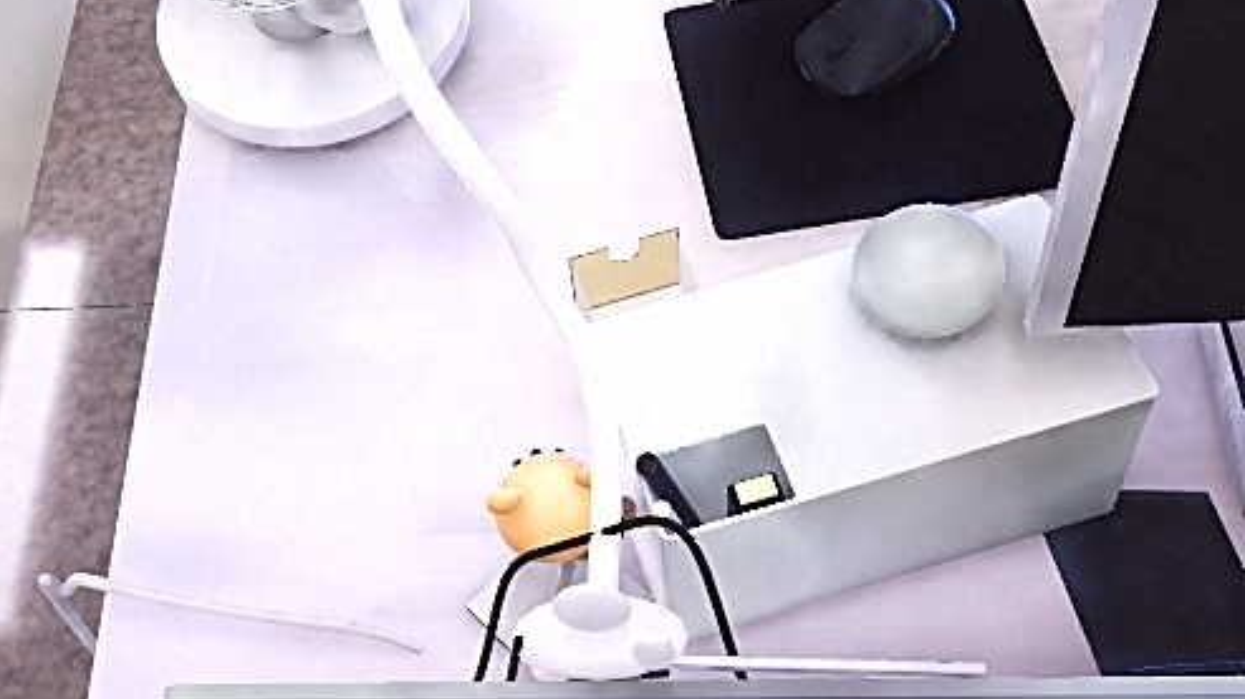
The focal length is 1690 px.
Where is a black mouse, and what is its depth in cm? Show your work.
Location: (864, 59)
Edges: (803, 73), (945, 2)
Size in the image = sqrt((945 - 803)^2 + (73 - 2)^2) = 159 px
True size: about 9.5 cm
Depth = focal length * true size / size in the image = 1690 * 9.5 / 159 = 101.0 cm
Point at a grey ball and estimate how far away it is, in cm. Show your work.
Location: (907, 248)
Edges: (851, 271), (1005, 271)
Size in the image = 1005 - 851 = 154 px
True size: about 6.7 cm
Depth = focal length * true size / size in the image = 1690 * 6.7 / 154 = 73.5 cm
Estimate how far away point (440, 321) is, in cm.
95.5
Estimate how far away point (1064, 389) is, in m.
0.750
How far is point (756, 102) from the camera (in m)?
1.016
